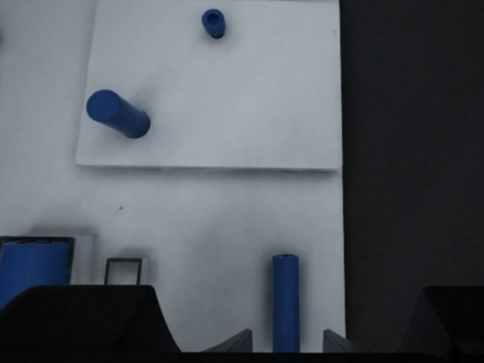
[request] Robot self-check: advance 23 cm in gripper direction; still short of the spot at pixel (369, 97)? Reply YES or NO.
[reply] NO.
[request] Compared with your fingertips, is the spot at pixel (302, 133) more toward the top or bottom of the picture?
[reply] Top.
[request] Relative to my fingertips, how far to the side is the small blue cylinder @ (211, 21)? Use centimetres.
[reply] Left by 4.5 cm.
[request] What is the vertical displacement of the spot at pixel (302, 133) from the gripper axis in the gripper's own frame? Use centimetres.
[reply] Up by 6.8 cm.
